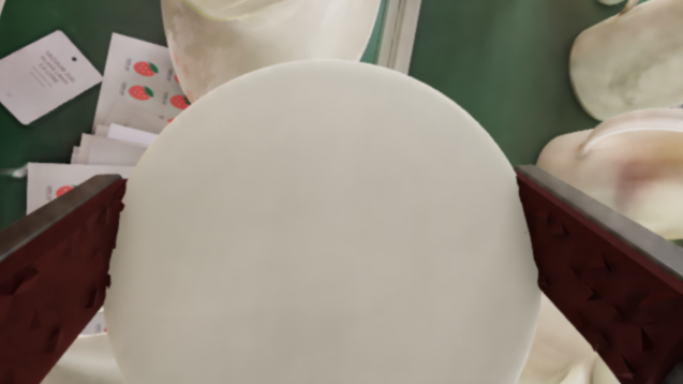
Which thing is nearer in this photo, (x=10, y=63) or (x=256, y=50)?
(x=256, y=50)

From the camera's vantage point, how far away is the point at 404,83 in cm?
7.3

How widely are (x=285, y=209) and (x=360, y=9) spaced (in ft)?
0.48

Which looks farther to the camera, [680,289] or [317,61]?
[317,61]

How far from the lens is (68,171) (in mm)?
260

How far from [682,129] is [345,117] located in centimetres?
39.1

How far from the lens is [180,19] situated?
18.2cm

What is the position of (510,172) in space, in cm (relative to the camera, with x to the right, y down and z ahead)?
(3.5, -0.4, 6.7)

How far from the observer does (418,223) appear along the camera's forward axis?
0.200 ft

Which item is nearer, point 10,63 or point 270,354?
point 270,354

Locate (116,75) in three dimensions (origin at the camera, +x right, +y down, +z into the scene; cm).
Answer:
(-19.7, -10.2, 28.2)

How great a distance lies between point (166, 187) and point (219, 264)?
19mm

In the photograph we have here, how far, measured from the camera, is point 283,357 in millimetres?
53

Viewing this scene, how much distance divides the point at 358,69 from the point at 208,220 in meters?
0.05

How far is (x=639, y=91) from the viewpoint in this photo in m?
0.43

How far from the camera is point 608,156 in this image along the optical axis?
0.37 meters

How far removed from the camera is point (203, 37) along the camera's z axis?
0.18 m
